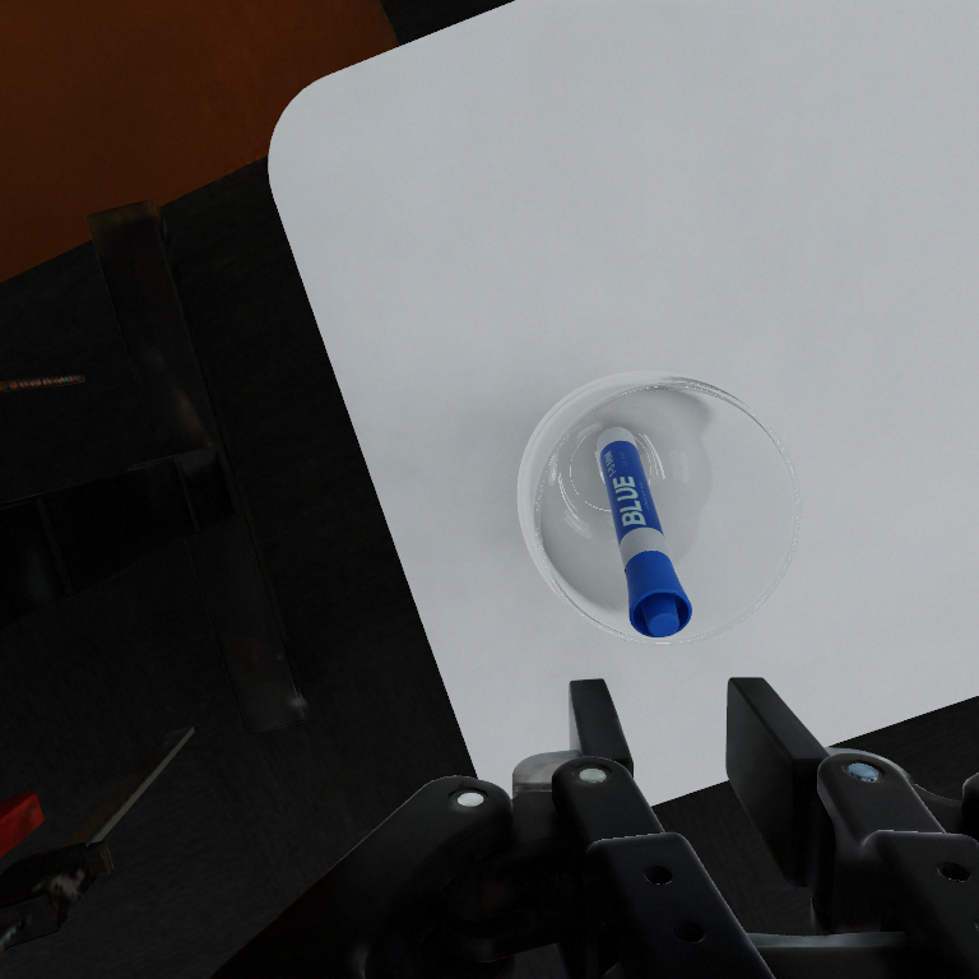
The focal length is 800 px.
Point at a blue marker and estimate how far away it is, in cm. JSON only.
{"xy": [627, 499], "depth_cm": 28.8}
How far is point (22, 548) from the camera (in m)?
0.51
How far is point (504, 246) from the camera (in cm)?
34.2
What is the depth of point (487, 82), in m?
0.33
